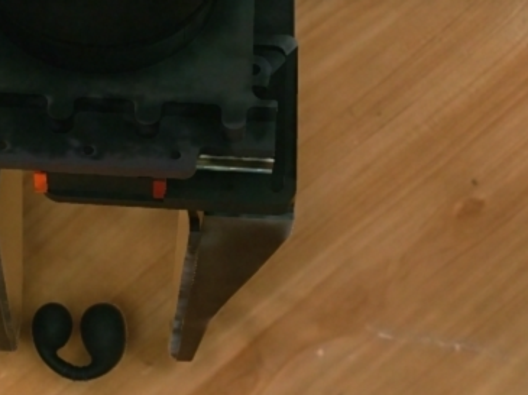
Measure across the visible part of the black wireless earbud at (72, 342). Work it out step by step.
True span: about 2.7 cm
Edges: (33, 342), (127, 342)
Apparent span = 127 - 33 = 94 px
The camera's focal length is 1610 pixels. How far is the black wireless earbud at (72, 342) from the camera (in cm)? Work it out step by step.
Depth = focal length * true span / apparent span = 1610 * 2.7 / 94 = 46.2 cm
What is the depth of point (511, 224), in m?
0.478
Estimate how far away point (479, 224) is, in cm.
47.7
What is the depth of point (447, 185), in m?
0.480
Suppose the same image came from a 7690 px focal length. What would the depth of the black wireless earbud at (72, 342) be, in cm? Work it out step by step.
Depth = focal length * true span / apparent span = 7690 * 2.7 / 94 = 220.9 cm
